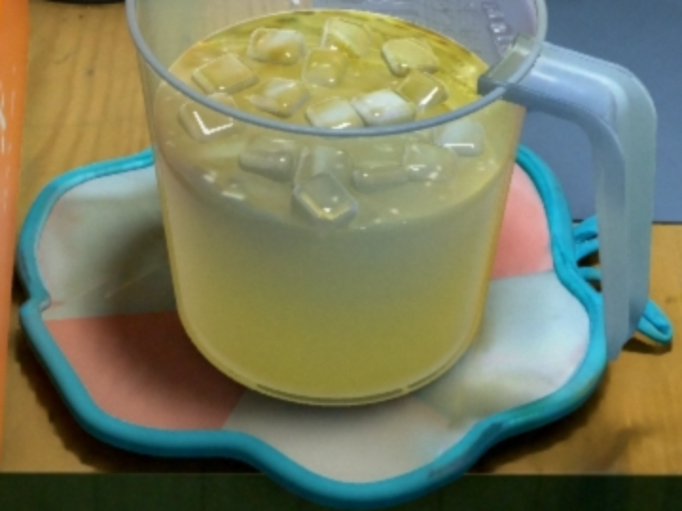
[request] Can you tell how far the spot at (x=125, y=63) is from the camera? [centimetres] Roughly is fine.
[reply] 87
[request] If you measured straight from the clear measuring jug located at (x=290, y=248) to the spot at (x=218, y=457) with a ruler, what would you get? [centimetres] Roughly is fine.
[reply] 8
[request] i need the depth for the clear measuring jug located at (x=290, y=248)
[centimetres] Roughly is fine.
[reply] 67
